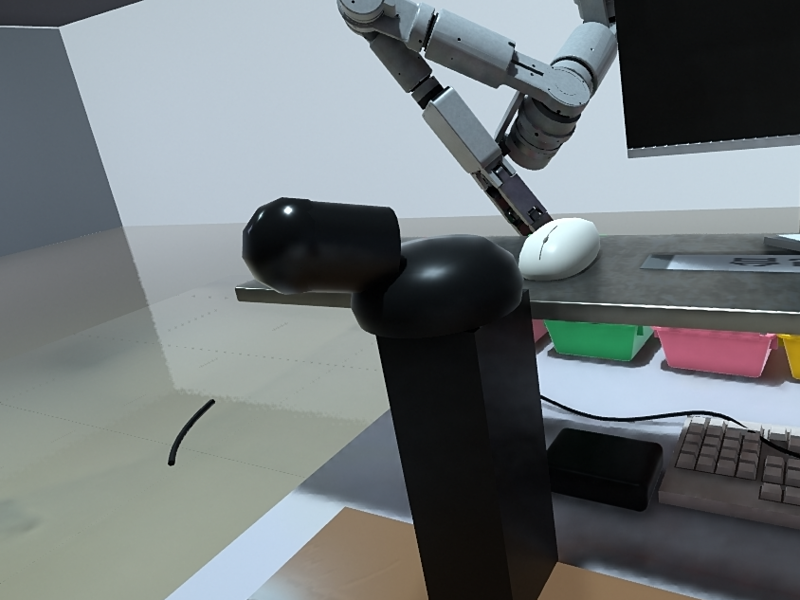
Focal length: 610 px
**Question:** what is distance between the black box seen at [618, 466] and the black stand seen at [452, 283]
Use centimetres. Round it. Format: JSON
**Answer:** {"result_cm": 31}

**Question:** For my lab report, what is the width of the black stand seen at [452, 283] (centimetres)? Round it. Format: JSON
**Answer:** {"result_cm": 8}

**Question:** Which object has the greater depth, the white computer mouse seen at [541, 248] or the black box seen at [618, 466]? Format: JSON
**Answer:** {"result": "black box"}

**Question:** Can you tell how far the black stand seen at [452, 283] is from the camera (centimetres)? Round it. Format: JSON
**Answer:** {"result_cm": 38}

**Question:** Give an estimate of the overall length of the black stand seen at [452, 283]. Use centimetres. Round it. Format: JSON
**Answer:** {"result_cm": 17}

